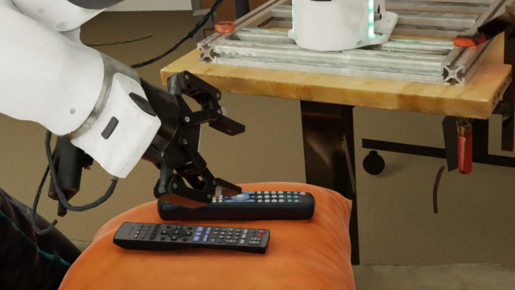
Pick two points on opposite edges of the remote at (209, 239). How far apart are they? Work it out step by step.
Actual size ≈ 19.4 cm
Opposite edges: (114, 235), (269, 243)
Size in the image = √((269 - 114)² + (243 - 235)²) = 155 px
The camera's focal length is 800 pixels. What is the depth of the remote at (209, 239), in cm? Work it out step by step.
Depth = focal length × actual size / size in the image = 800 × 19.4 / 155 = 100.1 cm
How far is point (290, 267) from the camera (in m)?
0.94
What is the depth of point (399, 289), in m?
1.26
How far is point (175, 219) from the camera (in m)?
1.05
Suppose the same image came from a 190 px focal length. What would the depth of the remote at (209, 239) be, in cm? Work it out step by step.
Depth = focal length × actual size / size in the image = 190 × 19.4 / 155 = 23.8 cm
